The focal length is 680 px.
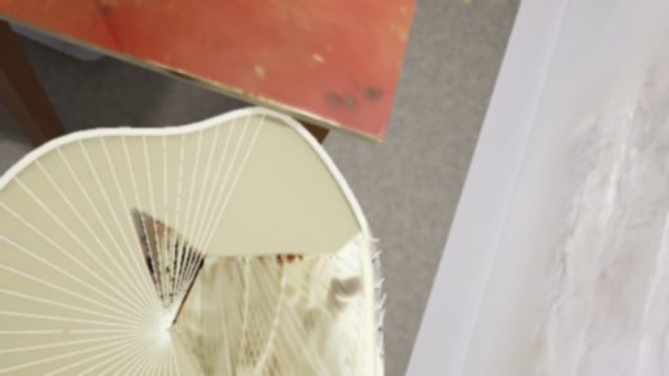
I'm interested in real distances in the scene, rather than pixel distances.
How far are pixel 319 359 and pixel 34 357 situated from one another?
30.1 cm

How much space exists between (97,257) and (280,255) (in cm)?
20.2

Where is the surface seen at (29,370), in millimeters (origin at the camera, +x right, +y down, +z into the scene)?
(-316, 189, 708)

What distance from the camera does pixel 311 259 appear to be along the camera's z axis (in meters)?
0.79

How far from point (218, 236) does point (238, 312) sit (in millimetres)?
89

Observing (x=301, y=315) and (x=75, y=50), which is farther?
(x=75, y=50)

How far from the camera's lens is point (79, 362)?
2.391 ft

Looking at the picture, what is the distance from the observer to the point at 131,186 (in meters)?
0.77

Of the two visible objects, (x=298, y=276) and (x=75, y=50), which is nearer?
(x=298, y=276)

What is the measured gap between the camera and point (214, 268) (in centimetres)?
78.6

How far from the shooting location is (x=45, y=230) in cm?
73.7

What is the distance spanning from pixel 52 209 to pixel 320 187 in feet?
0.97

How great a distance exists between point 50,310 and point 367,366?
0.35 m

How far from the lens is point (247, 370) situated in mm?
763

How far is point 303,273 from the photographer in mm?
786

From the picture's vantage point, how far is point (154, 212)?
0.77m

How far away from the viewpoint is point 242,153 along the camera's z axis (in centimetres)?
79.8

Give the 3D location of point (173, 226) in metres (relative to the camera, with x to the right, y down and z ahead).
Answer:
(-0.183, 0.044, 0.775)

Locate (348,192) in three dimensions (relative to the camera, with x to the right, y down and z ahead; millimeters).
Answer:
(16, 5, 779)

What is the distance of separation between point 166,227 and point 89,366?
16.8 centimetres
